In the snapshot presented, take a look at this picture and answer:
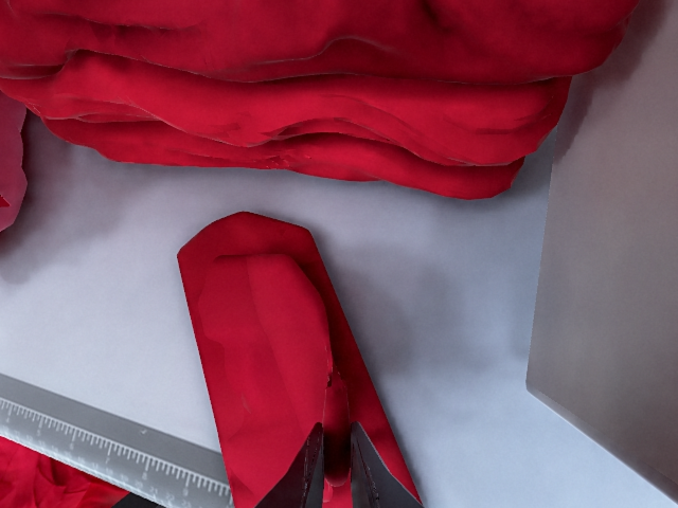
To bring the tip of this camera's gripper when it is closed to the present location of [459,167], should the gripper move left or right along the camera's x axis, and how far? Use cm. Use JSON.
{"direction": "right", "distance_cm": 5.2}

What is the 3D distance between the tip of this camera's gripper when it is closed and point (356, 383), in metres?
0.028

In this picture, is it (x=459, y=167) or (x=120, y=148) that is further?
(x=120, y=148)

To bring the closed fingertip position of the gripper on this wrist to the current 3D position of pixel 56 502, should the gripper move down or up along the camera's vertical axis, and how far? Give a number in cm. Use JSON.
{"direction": "down", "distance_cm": 34.0}

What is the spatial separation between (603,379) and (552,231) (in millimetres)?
55

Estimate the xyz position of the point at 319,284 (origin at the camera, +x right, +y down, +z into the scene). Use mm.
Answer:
(-10, 15, 131)

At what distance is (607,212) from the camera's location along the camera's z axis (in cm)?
7.6

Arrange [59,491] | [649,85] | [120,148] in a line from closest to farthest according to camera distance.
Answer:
[649,85]
[120,148]
[59,491]

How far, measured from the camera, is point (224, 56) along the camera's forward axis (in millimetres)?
86

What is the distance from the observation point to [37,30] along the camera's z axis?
0.308 feet

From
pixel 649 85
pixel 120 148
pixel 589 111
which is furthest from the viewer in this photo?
pixel 120 148

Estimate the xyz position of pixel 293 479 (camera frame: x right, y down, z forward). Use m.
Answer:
(-0.010, 0.050, 0.059)

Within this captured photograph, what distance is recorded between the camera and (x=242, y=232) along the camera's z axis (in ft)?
0.467

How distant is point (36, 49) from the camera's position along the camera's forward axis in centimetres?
10.0

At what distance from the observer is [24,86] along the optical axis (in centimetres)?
12.9

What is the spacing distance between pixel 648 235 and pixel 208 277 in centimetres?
16.2

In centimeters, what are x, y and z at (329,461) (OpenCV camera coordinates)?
(-0.3, 6.8, 8.7)

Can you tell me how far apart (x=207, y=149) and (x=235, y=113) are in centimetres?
4.3

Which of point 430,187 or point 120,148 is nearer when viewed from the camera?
point 430,187

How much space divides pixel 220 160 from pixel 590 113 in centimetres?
16.1

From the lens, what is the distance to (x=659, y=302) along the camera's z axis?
0.057 m

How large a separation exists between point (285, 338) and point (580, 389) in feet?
0.333

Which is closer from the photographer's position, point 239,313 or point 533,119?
point 533,119

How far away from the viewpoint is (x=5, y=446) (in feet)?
1.380

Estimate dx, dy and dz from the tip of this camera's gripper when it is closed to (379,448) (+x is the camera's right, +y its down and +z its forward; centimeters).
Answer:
(1.9, 2.5, 2.0)

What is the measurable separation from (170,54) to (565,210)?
15.3 centimetres

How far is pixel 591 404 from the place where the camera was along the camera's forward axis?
0.070 meters
